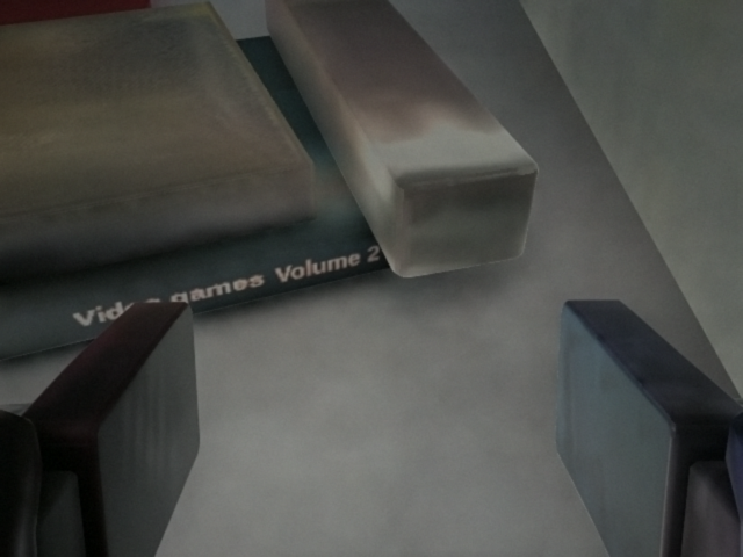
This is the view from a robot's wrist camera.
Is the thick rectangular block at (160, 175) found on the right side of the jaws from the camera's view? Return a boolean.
false
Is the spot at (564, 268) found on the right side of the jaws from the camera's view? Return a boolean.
true
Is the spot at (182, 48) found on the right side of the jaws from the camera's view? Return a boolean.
false
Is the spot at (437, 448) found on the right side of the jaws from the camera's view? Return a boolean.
true
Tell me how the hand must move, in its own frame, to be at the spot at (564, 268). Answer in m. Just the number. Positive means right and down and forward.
(0.052, 0.013, 0.105)
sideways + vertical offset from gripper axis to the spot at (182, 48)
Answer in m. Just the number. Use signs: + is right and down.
(-0.060, -0.047)
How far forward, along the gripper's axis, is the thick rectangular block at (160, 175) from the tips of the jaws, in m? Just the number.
0.085
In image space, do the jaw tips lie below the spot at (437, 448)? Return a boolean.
false
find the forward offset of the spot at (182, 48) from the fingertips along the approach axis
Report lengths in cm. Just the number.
15.4
